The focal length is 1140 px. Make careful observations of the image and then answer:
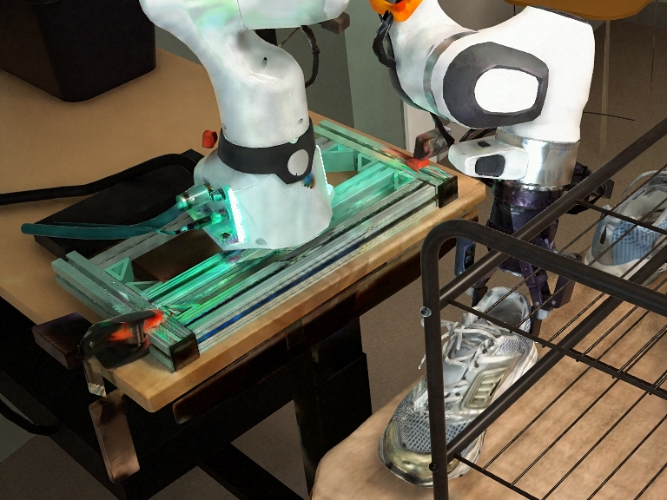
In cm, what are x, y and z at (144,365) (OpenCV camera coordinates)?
(-23.1, 14.1, 140.0)

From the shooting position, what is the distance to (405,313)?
2.66m

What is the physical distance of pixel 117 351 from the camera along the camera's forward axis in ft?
4.48

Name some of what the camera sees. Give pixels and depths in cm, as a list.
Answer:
- black metal shoe rack (486,237): 82.3 cm
- thick black cord (55,191): 172.9 cm

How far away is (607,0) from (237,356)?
186.1 cm

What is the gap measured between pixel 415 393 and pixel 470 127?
0.29 meters

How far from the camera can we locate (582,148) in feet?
10.44

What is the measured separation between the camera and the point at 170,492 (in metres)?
2.27

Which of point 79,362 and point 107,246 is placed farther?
point 107,246

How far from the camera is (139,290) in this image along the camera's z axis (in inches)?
57.82

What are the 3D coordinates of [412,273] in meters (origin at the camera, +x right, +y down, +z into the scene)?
(0.113, 0.033, 1.623)

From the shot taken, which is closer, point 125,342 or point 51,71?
point 125,342

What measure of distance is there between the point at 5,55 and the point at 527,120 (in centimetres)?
127.5

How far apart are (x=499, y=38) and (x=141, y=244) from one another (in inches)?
24.90

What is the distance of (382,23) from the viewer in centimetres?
118.0

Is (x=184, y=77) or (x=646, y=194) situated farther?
(x=184, y=77)

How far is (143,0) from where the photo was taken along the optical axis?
1325 mm

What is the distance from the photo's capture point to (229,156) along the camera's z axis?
1436 mm
